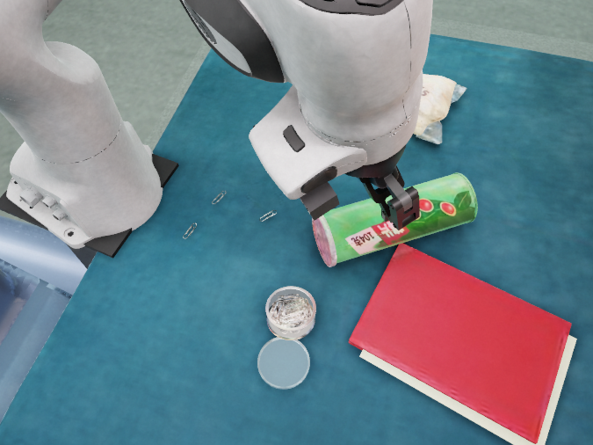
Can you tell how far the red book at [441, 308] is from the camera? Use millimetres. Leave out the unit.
601
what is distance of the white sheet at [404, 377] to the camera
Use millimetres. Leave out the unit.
561
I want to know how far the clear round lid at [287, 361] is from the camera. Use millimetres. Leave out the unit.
576
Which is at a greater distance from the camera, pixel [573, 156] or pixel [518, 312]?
pixel [573, 156]
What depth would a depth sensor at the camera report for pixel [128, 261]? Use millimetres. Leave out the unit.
650
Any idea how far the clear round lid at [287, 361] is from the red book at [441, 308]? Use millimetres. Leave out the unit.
198
